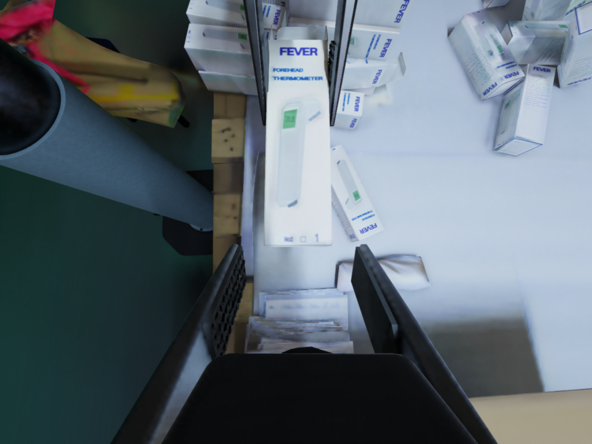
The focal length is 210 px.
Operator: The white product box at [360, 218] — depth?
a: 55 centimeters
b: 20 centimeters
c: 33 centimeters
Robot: c
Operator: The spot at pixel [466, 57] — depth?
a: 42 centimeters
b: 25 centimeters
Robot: a
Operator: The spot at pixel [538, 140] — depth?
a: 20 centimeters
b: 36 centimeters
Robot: b
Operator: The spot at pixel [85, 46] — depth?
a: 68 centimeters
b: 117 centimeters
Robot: a
